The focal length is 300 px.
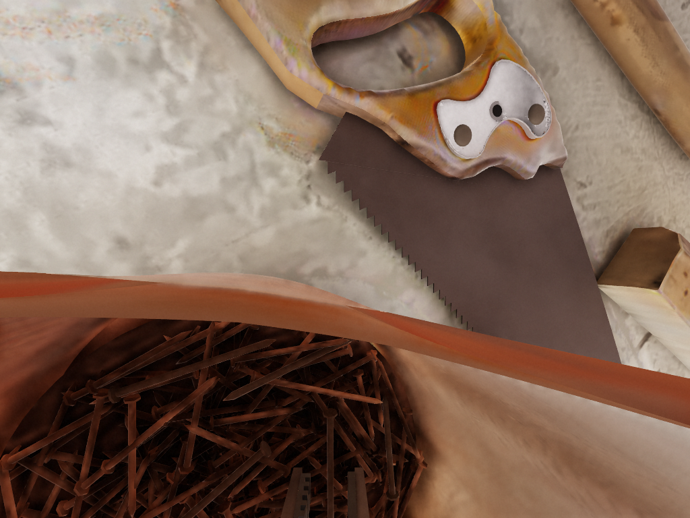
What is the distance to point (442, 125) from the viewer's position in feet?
0.505

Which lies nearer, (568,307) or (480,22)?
(480,22)

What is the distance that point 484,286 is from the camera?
194 millimetres

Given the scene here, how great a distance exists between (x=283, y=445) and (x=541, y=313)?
7.43 inches

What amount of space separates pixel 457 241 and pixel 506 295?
5.5cm

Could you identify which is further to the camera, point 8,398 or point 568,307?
point 568,307

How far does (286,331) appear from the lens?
0.446 feet

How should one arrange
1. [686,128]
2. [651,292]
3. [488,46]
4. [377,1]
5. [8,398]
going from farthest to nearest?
1. [686,128]
2. [651,292]
3. [488,46]
4. [377,1]
5. [8,398]

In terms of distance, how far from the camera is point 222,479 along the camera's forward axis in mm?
131

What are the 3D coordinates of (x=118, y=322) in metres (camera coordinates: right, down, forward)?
(-0.104, 0.029, 0.137)

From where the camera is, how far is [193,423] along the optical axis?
0.389ft

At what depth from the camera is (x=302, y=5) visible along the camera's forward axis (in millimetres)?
128

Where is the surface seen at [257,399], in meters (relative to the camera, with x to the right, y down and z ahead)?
(-0.037, 0.059, 0.126)

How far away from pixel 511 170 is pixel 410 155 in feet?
0.217

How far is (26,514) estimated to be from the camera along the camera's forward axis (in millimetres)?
111

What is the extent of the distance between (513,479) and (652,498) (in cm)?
6.2

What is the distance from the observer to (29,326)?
8.3 centimetres
